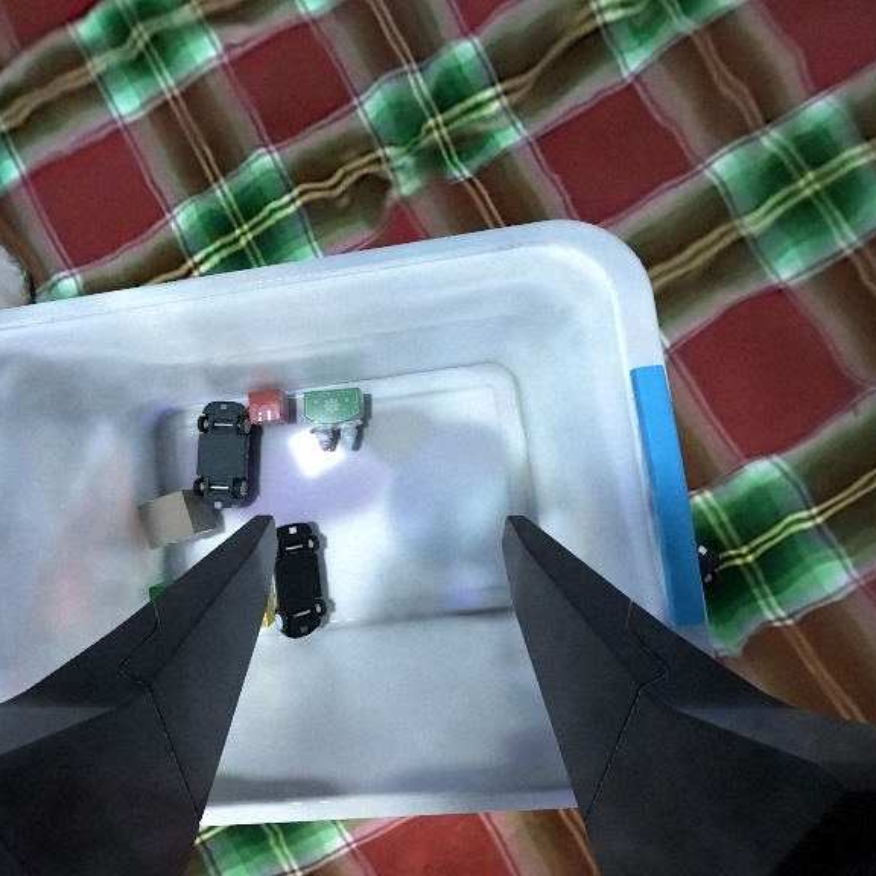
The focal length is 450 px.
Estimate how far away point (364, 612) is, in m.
0.261
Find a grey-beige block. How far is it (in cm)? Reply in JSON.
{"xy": [183, 519], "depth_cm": 24.5}
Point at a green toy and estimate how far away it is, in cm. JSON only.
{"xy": [320, 408], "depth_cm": 25.2}
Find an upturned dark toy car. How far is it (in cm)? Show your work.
Location: (233, 418)
Opposite edges: (218, 509), (226, 401)
Apparent size = sqrt((226 - 218)^2 + (509 - 401)^2) = 108 px
Physical size: about 6.1 cm
Depth = focal length * physical size / apparent size = 450 * 6.1 / 108 = 25.4 cm
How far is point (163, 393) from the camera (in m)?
0.248
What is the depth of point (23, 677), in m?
0.179
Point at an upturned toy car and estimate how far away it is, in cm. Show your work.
Location: (303, 566)
Opposite edges: (289, 523), (303, 636)
Apparent size = sqrt((303 - 289)^2 + (636 - 523)^2) = 114 px
Physical size: about 6.1 cm
Depth = focal length * physical size / apparent size = 450 * 6.1 / 114 = 24.1 cm
